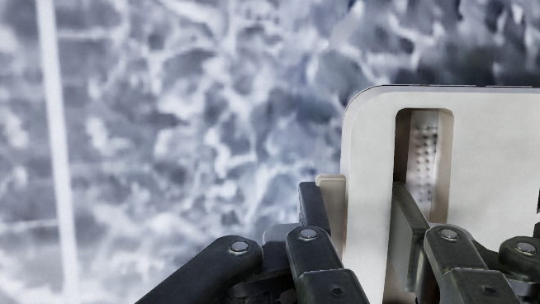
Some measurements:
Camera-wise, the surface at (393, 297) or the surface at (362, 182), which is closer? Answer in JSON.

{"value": "surface at (362, 182)"}

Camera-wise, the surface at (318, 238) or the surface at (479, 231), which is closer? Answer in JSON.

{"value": "surface at (318, 238)"}

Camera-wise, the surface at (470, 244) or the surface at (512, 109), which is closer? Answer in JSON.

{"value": "surface at (470, 244)"}

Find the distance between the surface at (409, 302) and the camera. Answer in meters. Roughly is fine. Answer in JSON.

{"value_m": 0.18}

